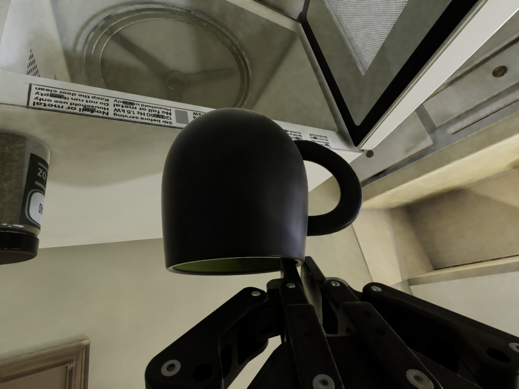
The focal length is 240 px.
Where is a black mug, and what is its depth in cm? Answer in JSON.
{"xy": [245, 167], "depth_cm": 12.8}
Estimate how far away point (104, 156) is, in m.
0.226
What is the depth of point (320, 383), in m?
0.062
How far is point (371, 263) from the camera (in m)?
1.023
